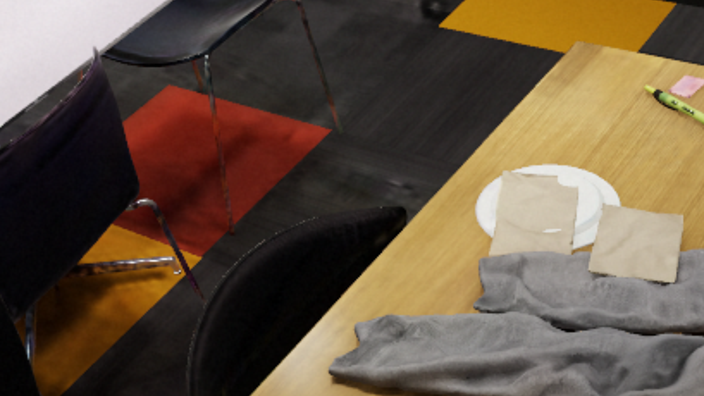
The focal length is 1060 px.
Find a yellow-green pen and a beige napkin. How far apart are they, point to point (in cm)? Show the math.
Yellow-green pen: at (689, 111), depth: about 152.6 cm
Beige napkin: at (630, 243), depth: about 134.7 cm
Gap across the image: about 25.4 cm
Depth gap = 152.6 - 134.7 = 17.9 cm
Distance = sqrt(gap across the image^2 + depth gap^2) = sqrt(25.4^2 + 17.9^2) = 31.1 cm
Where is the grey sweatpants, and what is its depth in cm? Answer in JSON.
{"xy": [419, 358], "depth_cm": 124.7}
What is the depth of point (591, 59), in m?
1.678
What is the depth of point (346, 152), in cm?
292.5
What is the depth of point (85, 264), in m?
2.618
